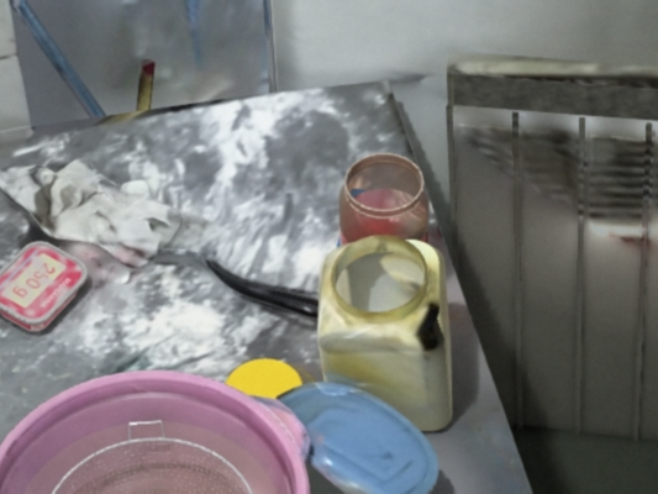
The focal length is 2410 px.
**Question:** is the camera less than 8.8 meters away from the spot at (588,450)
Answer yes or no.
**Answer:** Yes.

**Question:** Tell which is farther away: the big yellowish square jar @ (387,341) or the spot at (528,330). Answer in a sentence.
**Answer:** The farther one is the spot at (528,330).

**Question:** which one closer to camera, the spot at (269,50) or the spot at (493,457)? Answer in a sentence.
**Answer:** The spot at (493,457) is nearer the lens.

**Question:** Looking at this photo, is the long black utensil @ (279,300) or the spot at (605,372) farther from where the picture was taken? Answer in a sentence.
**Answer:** The spot at (605,372) is deeper.

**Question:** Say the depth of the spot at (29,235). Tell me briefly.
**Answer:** Around 3.11 meters.

